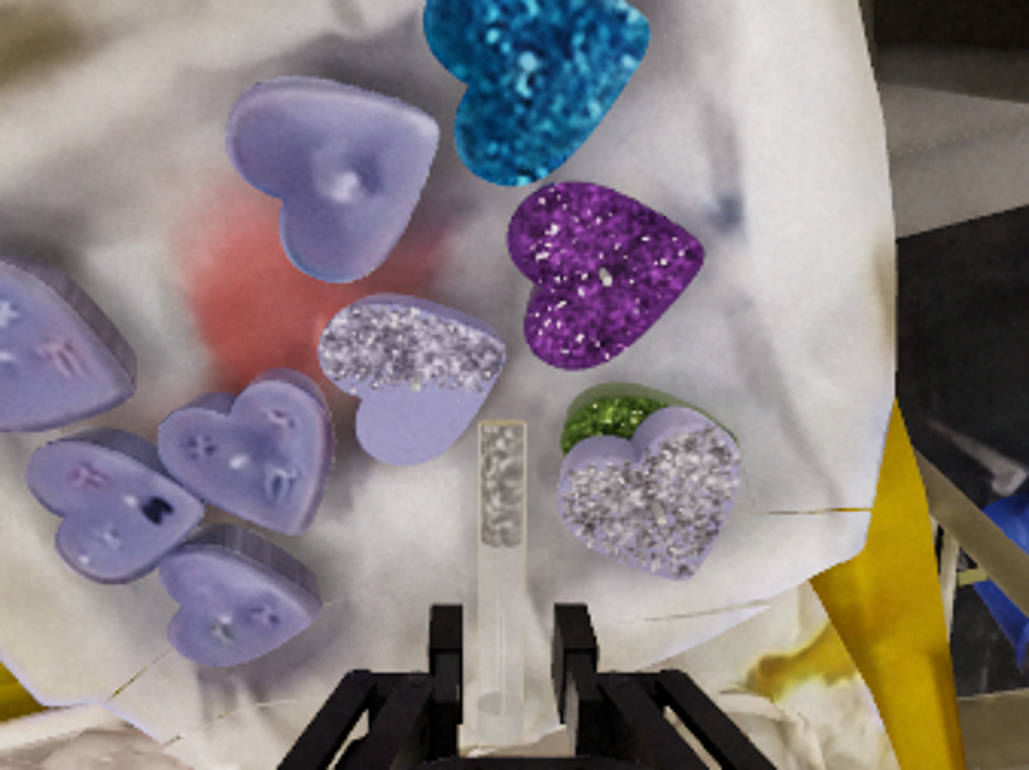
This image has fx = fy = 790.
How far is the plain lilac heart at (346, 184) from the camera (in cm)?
14.0
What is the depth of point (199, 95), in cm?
14.4
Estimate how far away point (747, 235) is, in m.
0.154
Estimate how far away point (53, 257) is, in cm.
16.6
